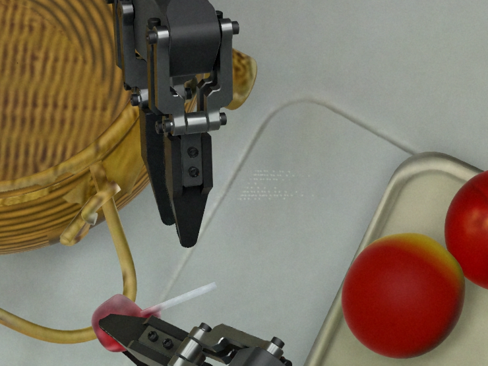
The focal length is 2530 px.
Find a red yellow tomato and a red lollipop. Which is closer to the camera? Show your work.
Red yellow tomato: at (395, 299), depth ≈ 139.4 cm
Red lollipop: at (101, 312), depth ≈ 125.8 cm
Comparison: 125.8 < 139.4
Closer to the camera: red lollipop
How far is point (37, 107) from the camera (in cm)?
148.7
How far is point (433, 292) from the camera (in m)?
1.40
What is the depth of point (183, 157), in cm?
120.7
